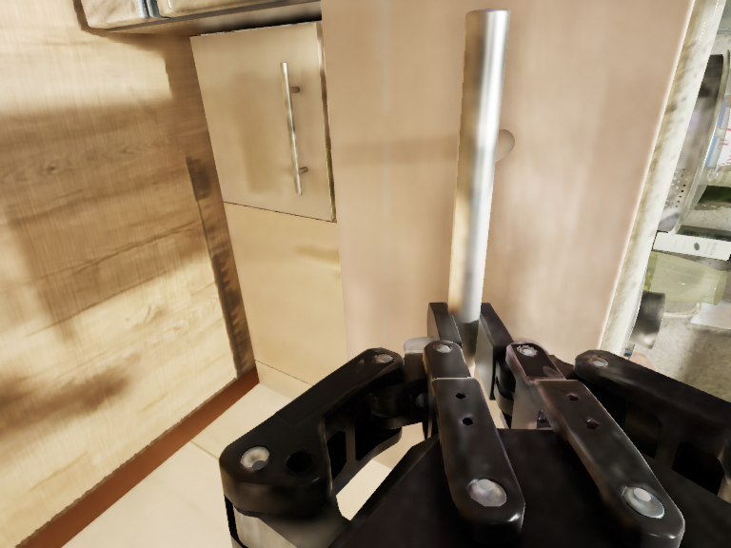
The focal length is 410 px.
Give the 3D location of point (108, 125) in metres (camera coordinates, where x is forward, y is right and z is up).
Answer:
(0.753, -0.474, 0.274)

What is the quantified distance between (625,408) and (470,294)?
0.056m

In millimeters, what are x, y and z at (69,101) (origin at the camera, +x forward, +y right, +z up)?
(696, -503, 294)

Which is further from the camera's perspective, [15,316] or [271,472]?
[15,316]

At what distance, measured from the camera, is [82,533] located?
0.739 meters

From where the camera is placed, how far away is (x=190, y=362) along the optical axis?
102.9 centimetres

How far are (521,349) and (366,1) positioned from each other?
139 mm

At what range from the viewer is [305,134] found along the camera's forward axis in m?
0.665

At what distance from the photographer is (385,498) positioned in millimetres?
78

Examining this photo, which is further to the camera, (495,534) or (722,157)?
(722,157)

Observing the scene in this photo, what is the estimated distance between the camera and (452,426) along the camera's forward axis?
0.086m

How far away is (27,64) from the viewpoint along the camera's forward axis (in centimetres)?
63.8

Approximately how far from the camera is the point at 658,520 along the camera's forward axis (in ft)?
0.215

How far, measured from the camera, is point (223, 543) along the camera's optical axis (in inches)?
27.97

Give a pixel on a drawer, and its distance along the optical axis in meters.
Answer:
(243, 116), 0.722 meters

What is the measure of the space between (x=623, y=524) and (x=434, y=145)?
0.445 ft

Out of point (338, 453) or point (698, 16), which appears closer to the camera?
point (338, 453)

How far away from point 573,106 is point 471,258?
0.059 m
